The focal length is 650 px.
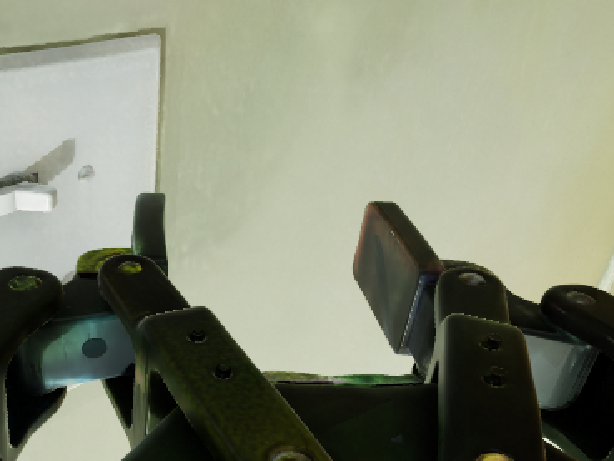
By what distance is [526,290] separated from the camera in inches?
32.52

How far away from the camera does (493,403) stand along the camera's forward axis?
9.1 centimetres

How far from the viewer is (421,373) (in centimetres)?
14.0

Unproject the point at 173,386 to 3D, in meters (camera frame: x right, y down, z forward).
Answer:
(-0.019, 0.022, 0.087)

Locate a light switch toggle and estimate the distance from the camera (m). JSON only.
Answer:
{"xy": [25, 192], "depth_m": 0.183}

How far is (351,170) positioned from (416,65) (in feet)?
0.222

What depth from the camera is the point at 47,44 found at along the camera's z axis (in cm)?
18.4

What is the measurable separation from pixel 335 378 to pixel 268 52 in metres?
0.192

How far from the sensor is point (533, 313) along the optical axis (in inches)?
5.33

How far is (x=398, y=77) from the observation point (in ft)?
1.205

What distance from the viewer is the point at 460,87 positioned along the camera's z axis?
1.436 ft

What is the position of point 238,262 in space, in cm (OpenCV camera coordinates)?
(-3.4, 1.5, 30.6)

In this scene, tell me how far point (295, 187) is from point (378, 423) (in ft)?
0.766

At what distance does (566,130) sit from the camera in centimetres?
68.0

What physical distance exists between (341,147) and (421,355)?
0.712ft
